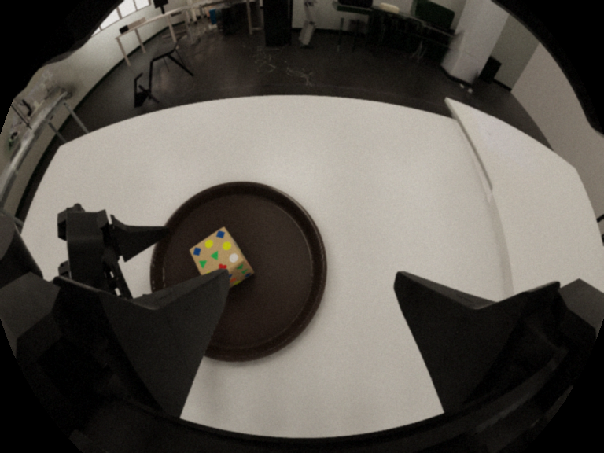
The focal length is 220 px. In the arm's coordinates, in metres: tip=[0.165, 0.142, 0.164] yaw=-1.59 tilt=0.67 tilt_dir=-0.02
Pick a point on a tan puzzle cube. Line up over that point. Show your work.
Tan puzzle cube: at (205, 252)
Where the gripper would land: (303, 304)
Offset right in the picture ≈ -0.124 m
Offset up in the picture ≈ 0.051 m
Picture right, in the arm's axes = (cos(yaw), sin(yaw)) = (cos(-1.59), sin(-1.59)) = (-0.019, -1.000)
Picture up, in the arm's axes = (-sin(yaw), cos(yaw)) = (1.000, -0.019)
Move = offset right × picture right + offset up × picture up = -0.124 × (-0.019, -1.000) + 0.051 × (1.000, -0.019) = (0.053, 0.123) m
New position = tip + move = (0.165, 0.142) + (0.053, 0.123) = (0.218, 0.265) m
Length of the move = √(0.053² + 0.123²) = 0.134 m
Lined up before moving (within 0.02 m)? 0.134 ≥ 0.02, so no
